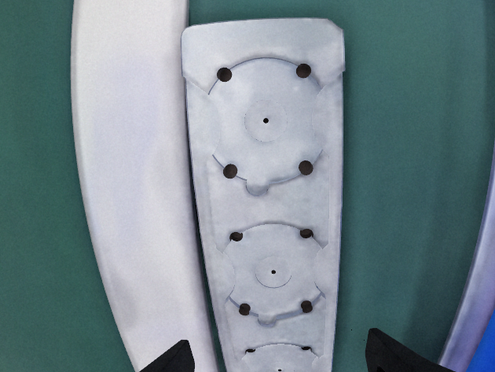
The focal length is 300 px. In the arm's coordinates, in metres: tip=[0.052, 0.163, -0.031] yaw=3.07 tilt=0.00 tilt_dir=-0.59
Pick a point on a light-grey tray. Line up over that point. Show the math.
Light-grey tray: pixel (272, 157)
Going straight down, the gripper lands at: (278, 342)
Error right in the image ≈ 0.000 m
Error up in the image ≈ 0.069 m
Image right, in the arm's axes = (cos(yaw), sin(yaw)) = (cos(3.07), sin(3.07)) = (-0.997, 0.072)
Image up, in the arm's axes = (-sin(yaw), cos(yaw)) = (-0.072, -0.997)
Move = error right · image right + error up · image up = 0.000 · (-0.997, 0.072) + 0.069 · (-0.072, -0.997) = (-0.005, -0.069) m
New position = tip + move = (0.052, 0.163) + (-0.005, -0.069) = (0.047, 0.094) m
Distance to move = √((-0.005)² + (-0.069)²) = 0.069 m
Already lined up (within 0.02 m)? 0.069 ≥ 0.02, so no
